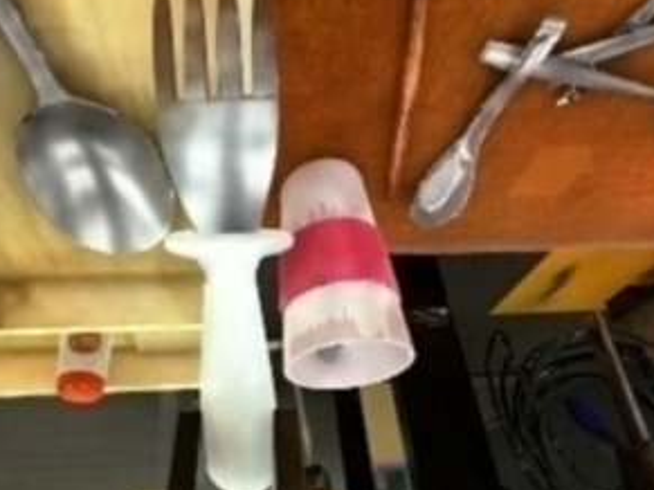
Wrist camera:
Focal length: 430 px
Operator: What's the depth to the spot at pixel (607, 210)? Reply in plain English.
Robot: Estimated at 484 millimeters.
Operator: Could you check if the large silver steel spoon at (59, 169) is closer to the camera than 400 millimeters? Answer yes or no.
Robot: yes
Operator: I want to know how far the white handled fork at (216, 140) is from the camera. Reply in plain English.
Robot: 101 millimeters from the camera.
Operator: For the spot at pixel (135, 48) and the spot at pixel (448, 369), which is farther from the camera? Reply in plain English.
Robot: Probably the spot at pixel (448, 369).
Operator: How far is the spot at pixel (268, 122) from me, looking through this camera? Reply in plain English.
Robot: Roughly 103 millimeters.
